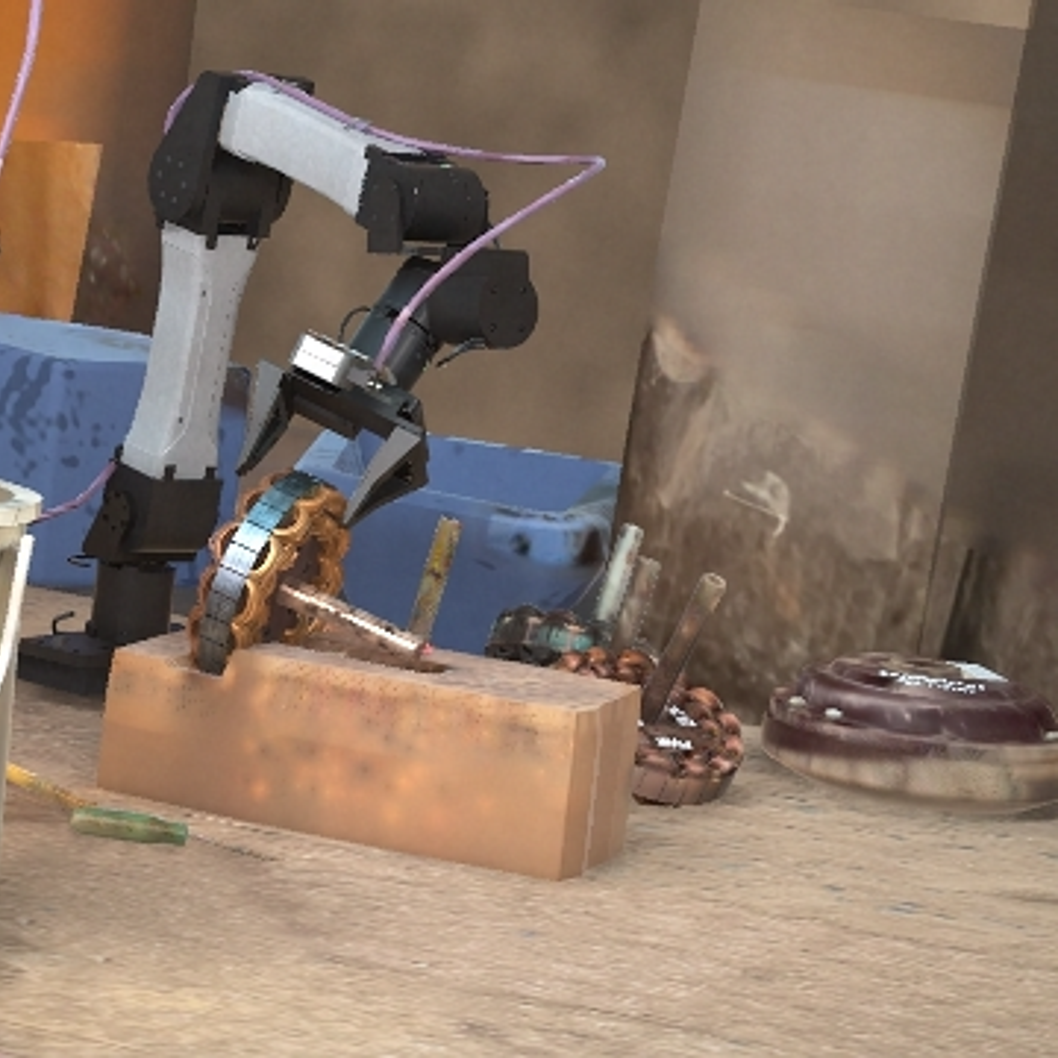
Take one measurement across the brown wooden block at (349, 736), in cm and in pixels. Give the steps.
Real span ≈ 37.9 cm
Endpoints: (106, 691), (631, 789)
Apparent span = sqrt((631 - 106)^2 + (789 - 691)^2) = 534 px
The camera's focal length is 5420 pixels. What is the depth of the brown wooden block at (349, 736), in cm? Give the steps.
Distance from the camera = focal length * real span / apparent span = 5420 * 37.9 / 534 = 384.7 cm
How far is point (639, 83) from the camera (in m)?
5.743
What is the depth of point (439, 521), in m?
4.331
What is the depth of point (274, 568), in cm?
381.9
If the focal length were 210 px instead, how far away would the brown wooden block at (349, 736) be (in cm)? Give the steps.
Distance from the camera = focal length * real span / apparent span = 210 * 37.9 / 534 = 14.9 cm
